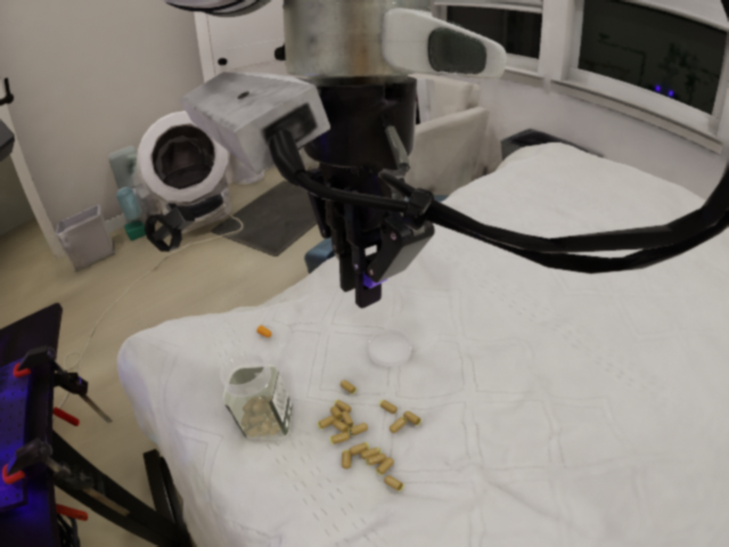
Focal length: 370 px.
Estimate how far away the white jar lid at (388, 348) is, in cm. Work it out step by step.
True size: about 6.6 cm
Endpoints: (369, 348), (411, 348)
Apparent size = 411 - 369 = 42 px
Depth = focal length * true size / apparent size = 370 * 6.6 / 42 = 58.1 cm
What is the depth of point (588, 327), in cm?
57.5
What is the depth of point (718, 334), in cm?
49.7
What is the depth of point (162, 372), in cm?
52.7
